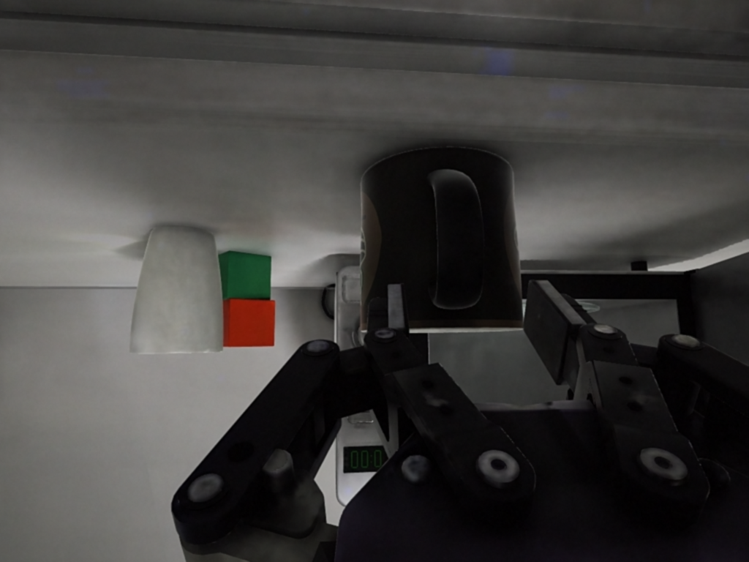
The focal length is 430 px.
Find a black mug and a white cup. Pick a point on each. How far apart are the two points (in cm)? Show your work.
Black mug: pixel (461, 271), depth ≈ 16.4 cm
White cup: pixel (183, 322), depth ≈ 33.2 cm
Gap in the image plane ≈ 18.4 cm
Depth gap = 33.2 - 16.4 = 16.8 cm
Distance = √(gap in the image plane² + depth gap²) = √(18.4² + 16.8²) = 24.9 cm
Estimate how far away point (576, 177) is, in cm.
25.7
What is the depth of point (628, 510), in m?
0.068
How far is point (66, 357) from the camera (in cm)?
70.2
